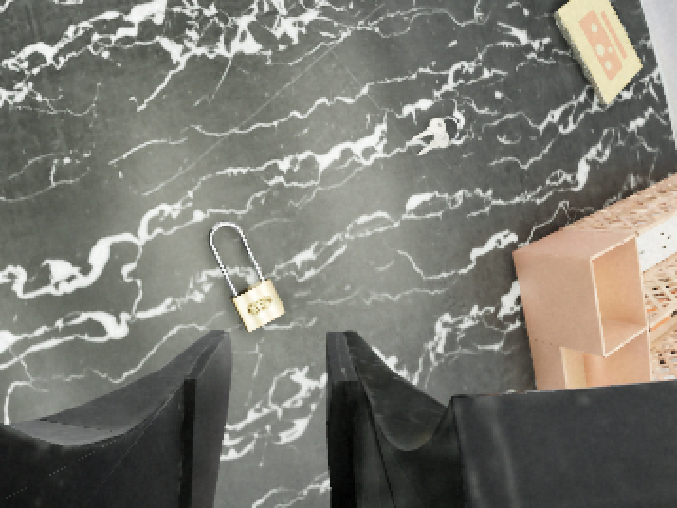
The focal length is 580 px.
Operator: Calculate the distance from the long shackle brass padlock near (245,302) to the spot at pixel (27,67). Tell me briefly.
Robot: They're about 21.0 centimetres apart.
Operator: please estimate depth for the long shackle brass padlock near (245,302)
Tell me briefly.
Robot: 37.9 centimetres, roughly.
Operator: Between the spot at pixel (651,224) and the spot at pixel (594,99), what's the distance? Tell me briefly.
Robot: The distance is about 15.4 centimetres.
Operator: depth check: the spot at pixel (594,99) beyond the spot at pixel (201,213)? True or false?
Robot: true
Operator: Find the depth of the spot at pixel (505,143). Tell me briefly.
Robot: The camera is 47.2 centimetres from the spot at pixel (505,143).
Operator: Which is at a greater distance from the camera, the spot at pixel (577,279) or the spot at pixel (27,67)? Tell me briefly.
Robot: The spot at pixel (577,279) is the farther one.
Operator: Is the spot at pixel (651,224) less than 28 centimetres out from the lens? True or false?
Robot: false
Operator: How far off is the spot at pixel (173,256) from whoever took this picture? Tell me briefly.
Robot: 36.8 centimetres from the camera.
